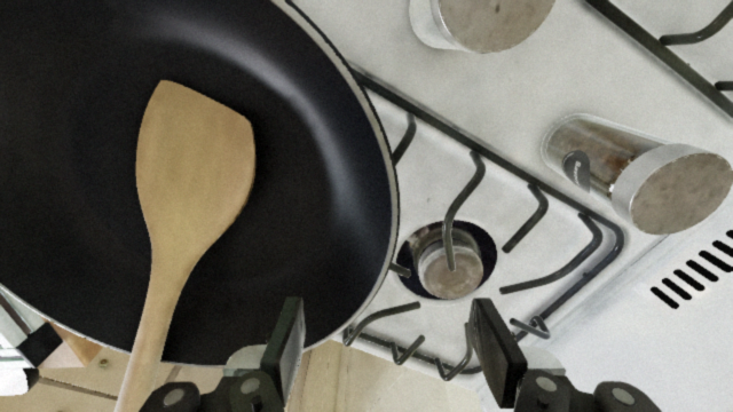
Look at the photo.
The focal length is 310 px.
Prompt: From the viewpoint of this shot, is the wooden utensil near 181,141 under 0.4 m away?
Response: Yes

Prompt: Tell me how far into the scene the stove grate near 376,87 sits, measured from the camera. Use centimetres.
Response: It's about 20.8 cm away.

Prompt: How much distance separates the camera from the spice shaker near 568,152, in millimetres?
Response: The spice shaker near 568,152 sits about 195 mm away.

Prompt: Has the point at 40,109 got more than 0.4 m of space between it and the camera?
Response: No

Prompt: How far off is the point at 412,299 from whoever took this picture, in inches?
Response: Its depth is about 13.1 in.

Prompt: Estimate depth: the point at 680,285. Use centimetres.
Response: I'd estimate 24.7 cm.

